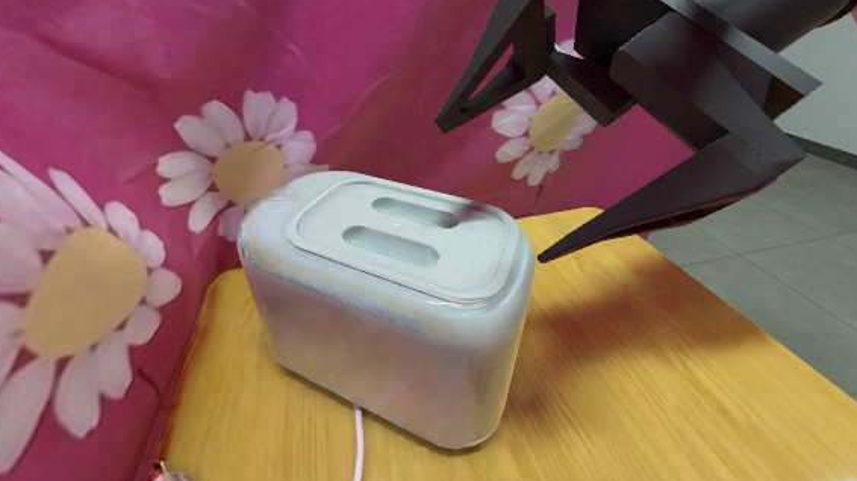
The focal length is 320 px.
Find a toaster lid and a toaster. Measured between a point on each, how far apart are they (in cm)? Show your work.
Toaster lid: at (433, 241), depth ≈ 21.7 cm
Toaster: at (349, 353), depth ≈ 22.5 cm
Gap in the image plane ≈ 10.0 cm
Depth gap = 22.5 − 21.7 = 0.8 cm
Total distance = √(gap in the image plane² + depth gap²) = √(10.0² + 0.8²) = 10.0 cm
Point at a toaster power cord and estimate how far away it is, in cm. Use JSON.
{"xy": [356, 480], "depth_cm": 23.7}
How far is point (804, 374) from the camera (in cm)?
31.3
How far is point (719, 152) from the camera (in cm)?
10.8
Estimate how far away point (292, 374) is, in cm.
30.8
